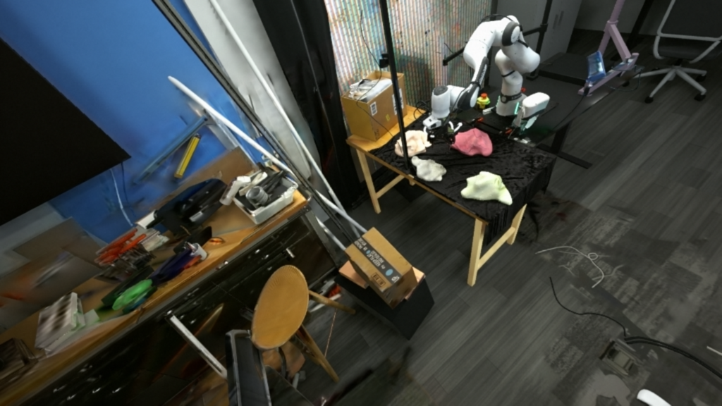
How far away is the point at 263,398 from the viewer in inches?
45.08

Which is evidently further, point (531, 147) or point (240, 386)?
point (531, 147)

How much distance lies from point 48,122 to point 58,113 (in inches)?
2.49

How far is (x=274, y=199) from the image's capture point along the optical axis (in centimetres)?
150.5

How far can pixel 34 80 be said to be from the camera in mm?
1179

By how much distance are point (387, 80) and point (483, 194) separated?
1.044 metres

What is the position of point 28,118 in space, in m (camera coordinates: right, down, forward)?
(-1.513, -0.384, 1.226)

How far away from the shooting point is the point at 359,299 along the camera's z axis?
1.638 metres

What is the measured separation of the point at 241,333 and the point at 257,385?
0.220 meters

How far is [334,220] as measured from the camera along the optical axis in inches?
84.53

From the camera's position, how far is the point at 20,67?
113.9 cm

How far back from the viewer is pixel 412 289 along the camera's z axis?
58.53 inches

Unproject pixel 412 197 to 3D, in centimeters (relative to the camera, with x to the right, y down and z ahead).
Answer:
(51.7, -5.3, 268.8)

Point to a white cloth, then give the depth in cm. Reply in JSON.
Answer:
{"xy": [426, 168], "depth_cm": 155.1}

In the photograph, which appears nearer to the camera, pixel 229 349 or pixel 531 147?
pixel 229 349

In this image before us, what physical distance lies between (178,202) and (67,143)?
22.06 inches

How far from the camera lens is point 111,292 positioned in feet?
4.552

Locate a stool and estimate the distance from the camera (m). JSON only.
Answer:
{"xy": [281, 290], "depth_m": 1.451}

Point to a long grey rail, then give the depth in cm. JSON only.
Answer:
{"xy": [239, 99], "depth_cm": 121.6}

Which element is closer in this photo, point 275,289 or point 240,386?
point 240,386
